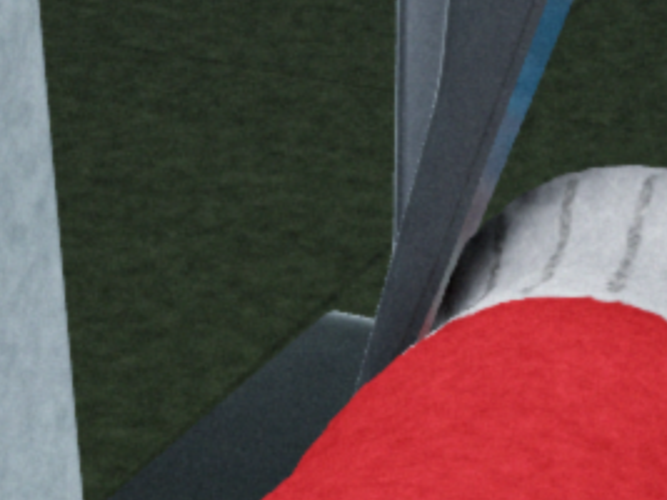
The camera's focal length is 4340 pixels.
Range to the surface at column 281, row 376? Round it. 59 centimetres
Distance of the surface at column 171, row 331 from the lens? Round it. 241 centimetres
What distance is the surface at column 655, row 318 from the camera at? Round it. 40 centimetres
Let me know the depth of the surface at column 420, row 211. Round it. 43 centimetres
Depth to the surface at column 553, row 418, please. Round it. 37 centimetres
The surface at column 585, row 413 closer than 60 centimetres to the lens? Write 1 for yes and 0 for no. 1
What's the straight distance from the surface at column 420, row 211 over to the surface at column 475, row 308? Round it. 2 centimetres
